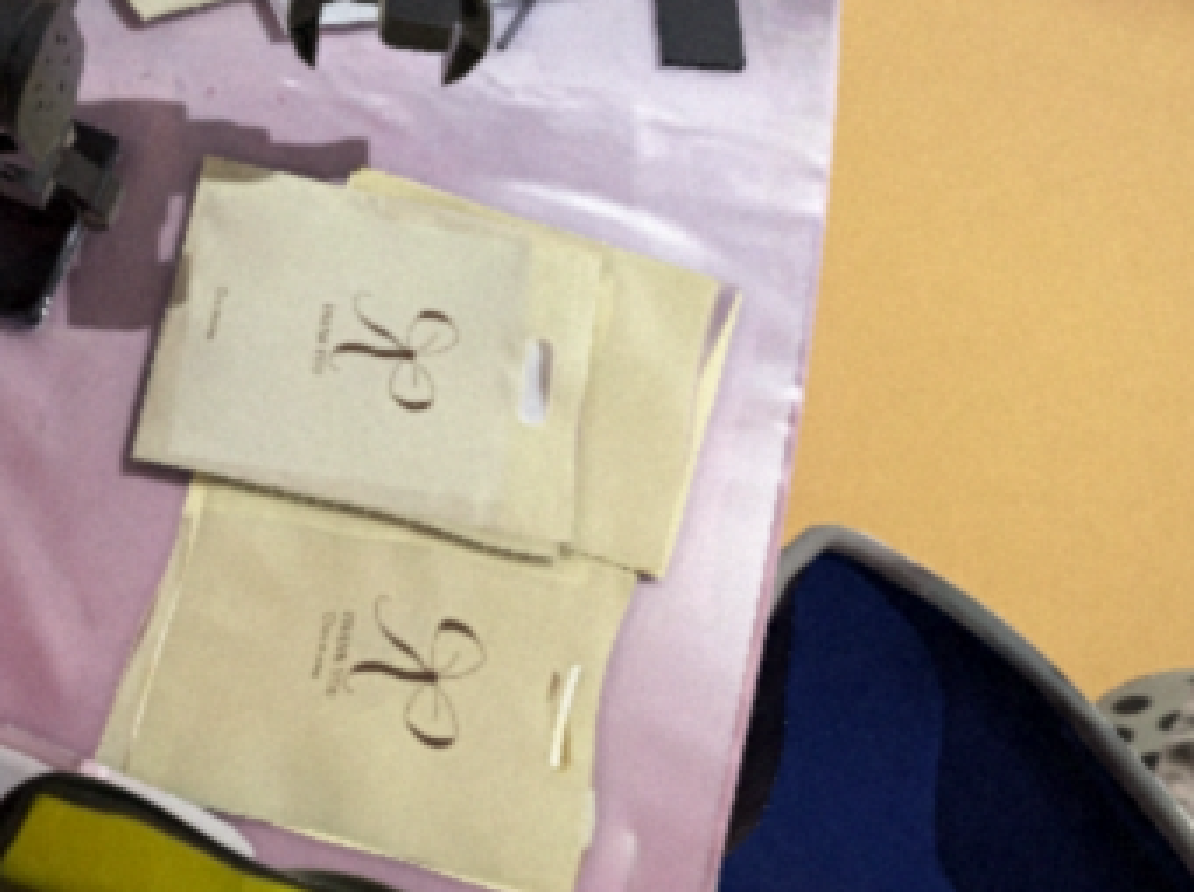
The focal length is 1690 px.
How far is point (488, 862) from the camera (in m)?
1.113
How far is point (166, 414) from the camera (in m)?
1.180
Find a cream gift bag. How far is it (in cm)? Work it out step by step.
Position in the image: (334, 362)
Opposite edges: (171, 306), (584, 391)
Size in pixels = sqrt((584 - 171)^2 + (391 - 306)^2) = 422 px
Real size ≈ 30.9 cm
Depth = focal length * real size / size in pixels = 1690 * 30.9 / 422 = 123.7 cm
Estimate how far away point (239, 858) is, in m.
1.023
